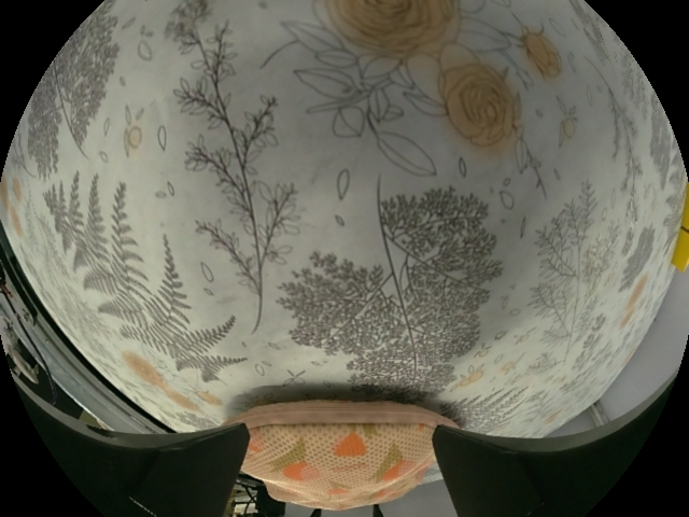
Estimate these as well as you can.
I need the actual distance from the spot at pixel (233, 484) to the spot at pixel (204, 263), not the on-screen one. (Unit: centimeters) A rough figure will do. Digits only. 9
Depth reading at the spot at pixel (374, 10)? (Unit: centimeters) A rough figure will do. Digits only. 4
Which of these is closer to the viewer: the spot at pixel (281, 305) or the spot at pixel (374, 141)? spot at pixel (374, 141)
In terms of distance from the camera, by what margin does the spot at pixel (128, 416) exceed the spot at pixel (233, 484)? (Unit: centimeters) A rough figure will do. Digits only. 13
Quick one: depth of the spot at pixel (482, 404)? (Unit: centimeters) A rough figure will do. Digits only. 15
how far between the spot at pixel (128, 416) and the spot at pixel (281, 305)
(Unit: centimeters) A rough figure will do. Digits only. 36
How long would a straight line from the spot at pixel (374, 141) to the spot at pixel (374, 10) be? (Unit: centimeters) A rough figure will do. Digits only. 4
